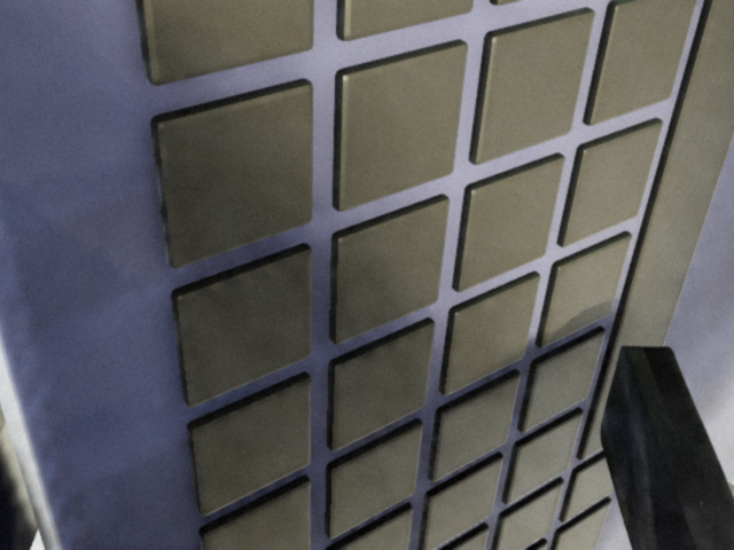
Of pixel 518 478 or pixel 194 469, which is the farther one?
pixel 518 478

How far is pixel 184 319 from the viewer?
8.8 centimetres

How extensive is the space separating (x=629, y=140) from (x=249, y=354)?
59 millimetres

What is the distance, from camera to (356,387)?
112mm

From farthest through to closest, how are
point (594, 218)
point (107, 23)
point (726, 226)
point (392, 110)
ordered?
point (726, 226) > point (594, 218) > point (392, 110) > point (107, 23)

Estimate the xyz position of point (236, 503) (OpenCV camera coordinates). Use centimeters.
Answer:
(-1.7, 2.9, 11.2)

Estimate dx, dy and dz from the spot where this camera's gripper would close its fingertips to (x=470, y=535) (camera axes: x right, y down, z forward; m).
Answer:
(0.024, 0.037, 0.011)

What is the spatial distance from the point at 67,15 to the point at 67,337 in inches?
1.20

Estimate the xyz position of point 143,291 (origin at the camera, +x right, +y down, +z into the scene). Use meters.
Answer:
(-0.022, 0.002, 0.085)

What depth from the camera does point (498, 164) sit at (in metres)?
0.11

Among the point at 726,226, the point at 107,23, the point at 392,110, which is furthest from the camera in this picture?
the point at 726,226

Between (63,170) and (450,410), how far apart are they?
0.07 meters

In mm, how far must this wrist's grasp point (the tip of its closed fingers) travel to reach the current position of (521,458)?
39

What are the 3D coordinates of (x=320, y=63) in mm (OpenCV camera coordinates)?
(-4, -20, 83)

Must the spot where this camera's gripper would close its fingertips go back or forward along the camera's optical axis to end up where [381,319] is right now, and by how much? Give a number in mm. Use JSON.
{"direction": "back", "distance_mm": 38}

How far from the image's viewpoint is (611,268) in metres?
0.13

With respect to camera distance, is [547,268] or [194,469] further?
[547,268]

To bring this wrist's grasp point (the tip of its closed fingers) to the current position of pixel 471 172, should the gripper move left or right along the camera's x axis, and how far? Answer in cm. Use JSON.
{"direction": "right", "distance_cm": 1.8}

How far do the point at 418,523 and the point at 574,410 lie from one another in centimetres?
3.5

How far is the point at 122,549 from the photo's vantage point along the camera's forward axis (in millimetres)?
104

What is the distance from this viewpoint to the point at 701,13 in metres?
0.11

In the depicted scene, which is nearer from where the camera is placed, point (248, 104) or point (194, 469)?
point (248, 104)

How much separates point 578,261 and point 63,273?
0.07m

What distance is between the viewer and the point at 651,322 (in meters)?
0.15

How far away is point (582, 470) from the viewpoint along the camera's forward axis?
0.17m

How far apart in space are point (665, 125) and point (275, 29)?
0.07 metres

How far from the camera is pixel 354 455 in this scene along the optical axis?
0.12 metres
